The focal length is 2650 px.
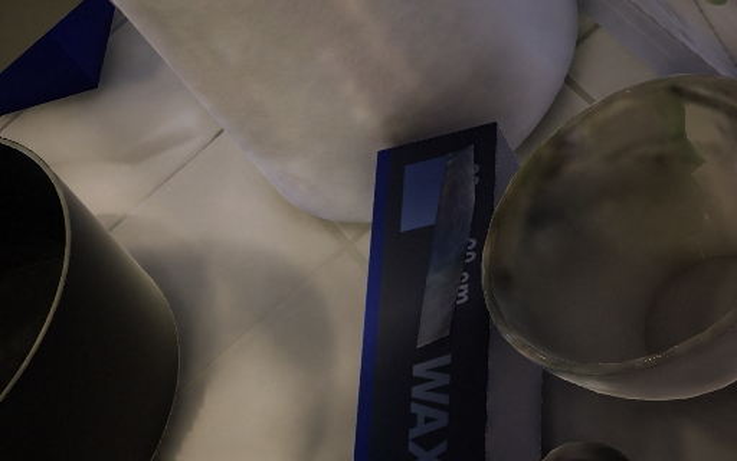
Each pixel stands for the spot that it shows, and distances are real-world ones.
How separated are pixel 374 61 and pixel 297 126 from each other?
0.05 m

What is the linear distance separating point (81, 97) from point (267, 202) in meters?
0.15

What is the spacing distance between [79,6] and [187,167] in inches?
4.52

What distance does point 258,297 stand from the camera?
3.595 ft

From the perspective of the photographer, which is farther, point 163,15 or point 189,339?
point 189,339

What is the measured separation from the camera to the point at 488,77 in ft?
3.42

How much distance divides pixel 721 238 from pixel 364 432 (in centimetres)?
15.4

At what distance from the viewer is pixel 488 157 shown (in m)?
1.00

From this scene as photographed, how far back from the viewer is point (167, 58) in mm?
1044

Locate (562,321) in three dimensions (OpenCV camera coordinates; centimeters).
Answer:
(7.0, 3.3, 96.2)

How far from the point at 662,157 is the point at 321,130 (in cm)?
14.1

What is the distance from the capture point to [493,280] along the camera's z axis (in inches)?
37.18

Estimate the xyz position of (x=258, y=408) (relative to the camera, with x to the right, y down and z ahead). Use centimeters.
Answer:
(-4.4, 7.1, 105.8)

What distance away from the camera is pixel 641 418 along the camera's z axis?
0.96m

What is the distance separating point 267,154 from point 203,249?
3.05 inches

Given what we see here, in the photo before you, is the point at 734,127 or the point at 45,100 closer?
the point at 734,127

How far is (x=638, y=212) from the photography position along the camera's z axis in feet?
3.23

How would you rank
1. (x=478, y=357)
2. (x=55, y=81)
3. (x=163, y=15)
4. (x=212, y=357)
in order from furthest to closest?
1. (x=55, y=81)
2. (x=212, y=357)
3. (x=163, y=15)
4. (x=478, y=357)

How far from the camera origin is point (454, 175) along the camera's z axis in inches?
39.47

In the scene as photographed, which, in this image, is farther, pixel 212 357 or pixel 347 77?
pixel 212 357

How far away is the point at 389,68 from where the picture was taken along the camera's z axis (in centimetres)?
101.7

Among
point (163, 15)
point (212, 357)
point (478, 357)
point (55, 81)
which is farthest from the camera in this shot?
point (55, 81)

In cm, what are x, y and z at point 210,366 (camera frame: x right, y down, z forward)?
(-6.5, 5.6, 108.6)
